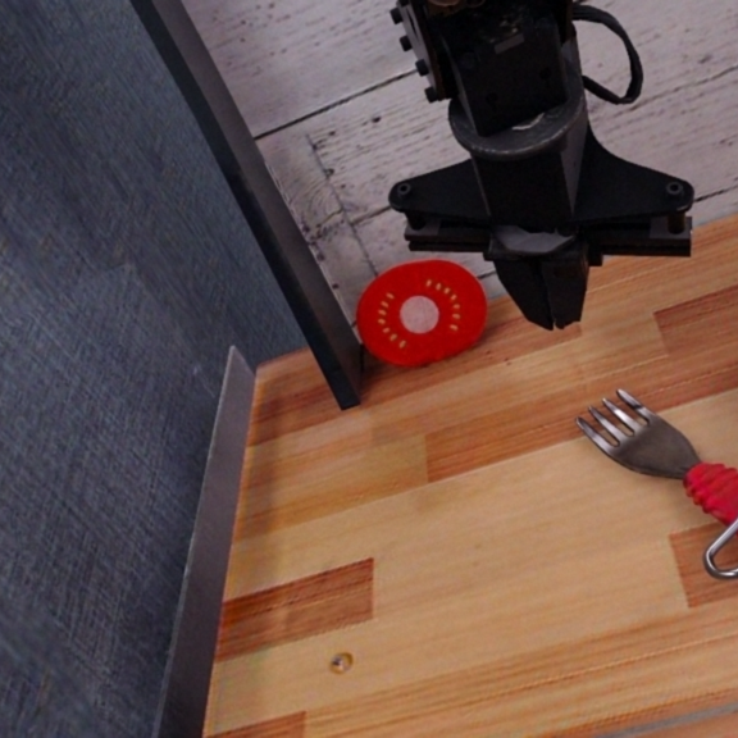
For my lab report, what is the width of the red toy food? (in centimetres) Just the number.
6.0

